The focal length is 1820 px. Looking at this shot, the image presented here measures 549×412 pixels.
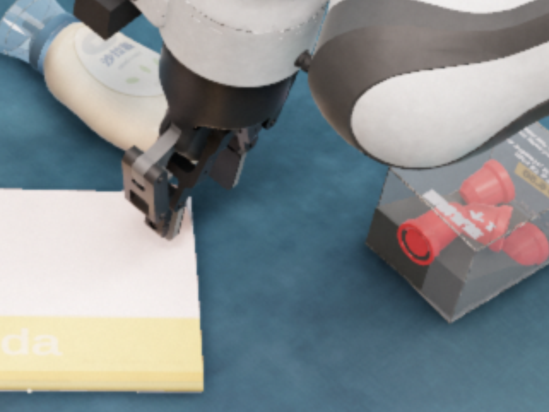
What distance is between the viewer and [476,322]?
1144 mm

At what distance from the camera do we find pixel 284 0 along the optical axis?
92.9 cm

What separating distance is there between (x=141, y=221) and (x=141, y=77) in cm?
9.3

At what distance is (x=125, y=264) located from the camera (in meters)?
1.123

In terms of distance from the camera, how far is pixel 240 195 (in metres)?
1.182

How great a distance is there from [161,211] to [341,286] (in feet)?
0.476

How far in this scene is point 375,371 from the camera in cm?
111.0

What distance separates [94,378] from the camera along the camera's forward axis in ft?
3.515

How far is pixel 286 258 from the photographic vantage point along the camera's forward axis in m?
1.155

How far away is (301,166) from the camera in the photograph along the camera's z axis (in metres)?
1.204

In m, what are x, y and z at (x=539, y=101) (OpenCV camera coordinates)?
(0.123, -0.048, 0.843)

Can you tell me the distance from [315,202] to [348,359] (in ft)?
0.404

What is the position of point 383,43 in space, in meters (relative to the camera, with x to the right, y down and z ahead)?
(0.050, -0.074, 0.830)
